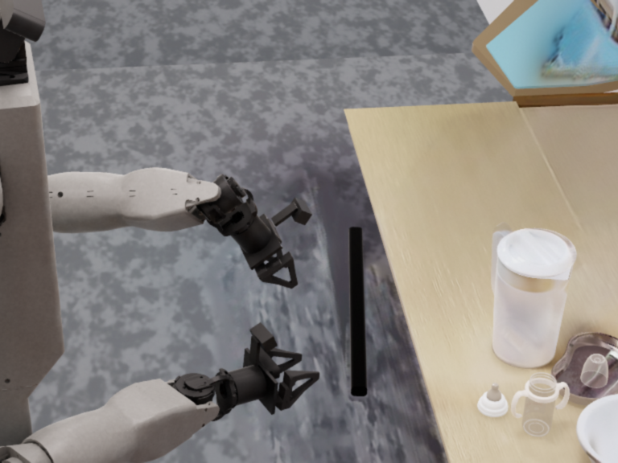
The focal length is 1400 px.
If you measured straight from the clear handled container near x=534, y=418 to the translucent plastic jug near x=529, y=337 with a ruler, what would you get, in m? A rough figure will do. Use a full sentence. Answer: A string stretched from the clear handled container near x=534, y=418 to the translucent plastic jug near x=529, y=337 would measure 0.2 m.
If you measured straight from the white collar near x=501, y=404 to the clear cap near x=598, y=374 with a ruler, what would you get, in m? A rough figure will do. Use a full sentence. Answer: A string stretched from the white collar near x=501, y=404 to the clear cap near x=598, y=374 would measure 0.2 m.
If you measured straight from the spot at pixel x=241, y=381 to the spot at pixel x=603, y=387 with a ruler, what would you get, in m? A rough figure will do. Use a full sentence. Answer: A string stretched from the spot at pixel x=241, y=381 to the spot at pixel x=603, y=387 would measure 0.6 m.
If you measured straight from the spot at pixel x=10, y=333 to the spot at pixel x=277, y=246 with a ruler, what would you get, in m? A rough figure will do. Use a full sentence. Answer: A string stretched from the spot at pixel x=10, y=333 to the spot at pixel x=277, y=246 would measure 0.6 m.
